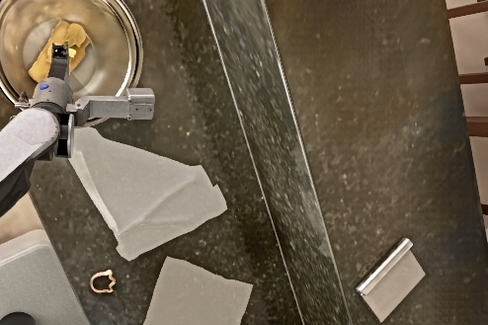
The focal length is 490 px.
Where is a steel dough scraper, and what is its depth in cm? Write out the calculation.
Location: (402, 271)
Opposite edges: (367, 306), (414, 256)
Span in pixels = sqrt((414 - 367)**2 + (306 - 256)**2) = 69 px
True span ~ 15.2 cm
Depth = focal length * true span / span in pixels = 490 * 15.2 / 69 = 107.9 cm
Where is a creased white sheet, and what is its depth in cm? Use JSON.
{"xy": [168, 192], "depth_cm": 105.3}
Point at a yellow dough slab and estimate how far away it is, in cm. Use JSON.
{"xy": [56, 36], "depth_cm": 91.1}
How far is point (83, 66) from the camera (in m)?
0.956
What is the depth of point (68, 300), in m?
1.655
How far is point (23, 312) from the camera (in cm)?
160.2
